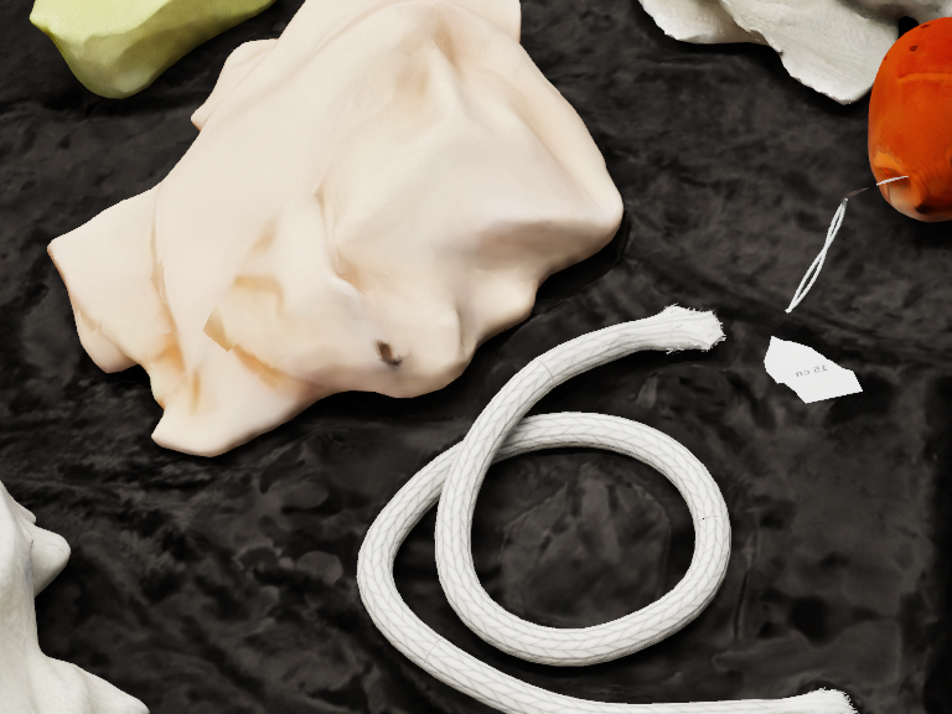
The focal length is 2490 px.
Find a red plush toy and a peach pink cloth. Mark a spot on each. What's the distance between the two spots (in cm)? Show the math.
Red plush toy: pixel (930, 118), depth ≈ 95.7 cm
Peach pink cloth: pixel (340, 192), depth ≈ 96.8 cm
Difference in the image plane ≈ 23.0 cm
Depth difference = 96.8 - 95.7 = 1.1 cm
Distance = √(difference in the image plane² + depth difference²) = √(23.0² + 1.1²) = 23.0 cm
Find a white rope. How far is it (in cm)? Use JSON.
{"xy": [709, 507], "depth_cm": 91.5}
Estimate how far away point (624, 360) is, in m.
0.97
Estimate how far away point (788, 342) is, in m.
0.97
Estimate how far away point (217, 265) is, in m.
0.97
